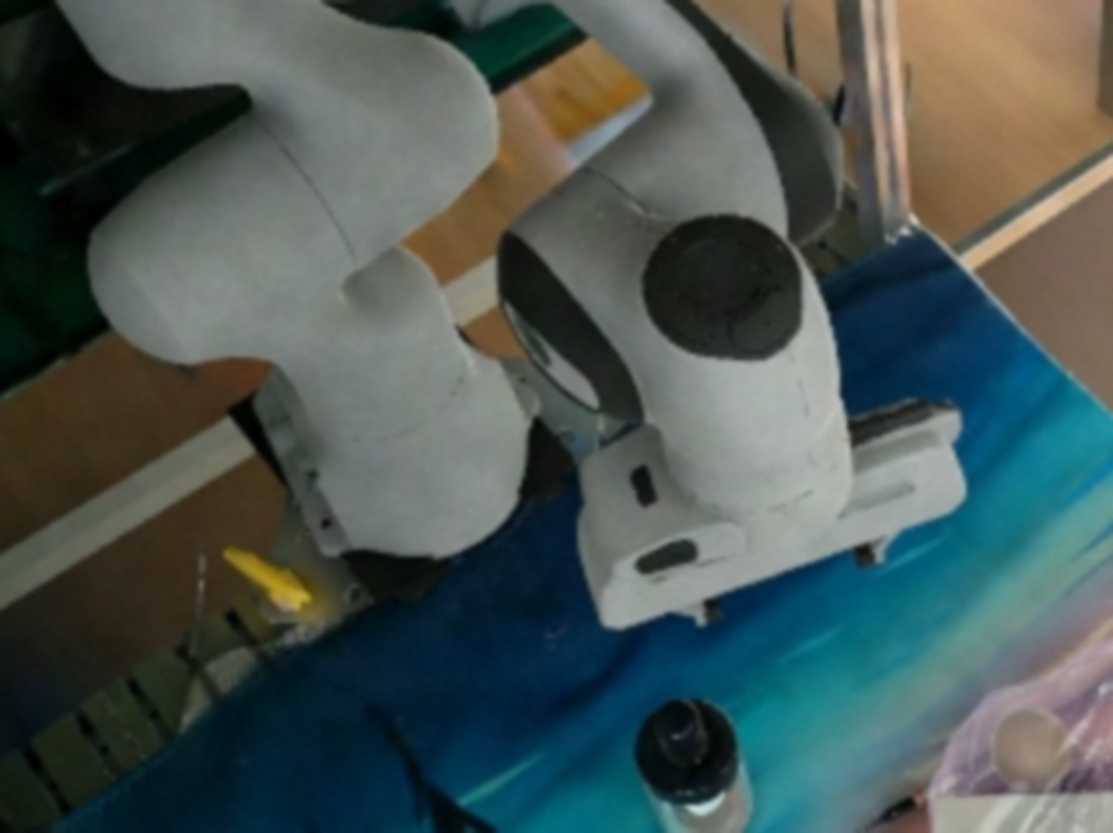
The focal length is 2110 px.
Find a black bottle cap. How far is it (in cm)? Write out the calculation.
Pixel: (694, 743)
Opposite edges: (634, 752), (741, 752)
Apparent size = 741 - 634 = 107 px
True size ≈ 6.7 cm
Depth = focal length · true size / apparent size = 2110 · 6.7 / 107 = 132.1 cm
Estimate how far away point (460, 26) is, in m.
1.79
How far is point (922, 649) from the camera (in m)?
1.46
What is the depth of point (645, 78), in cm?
102.5
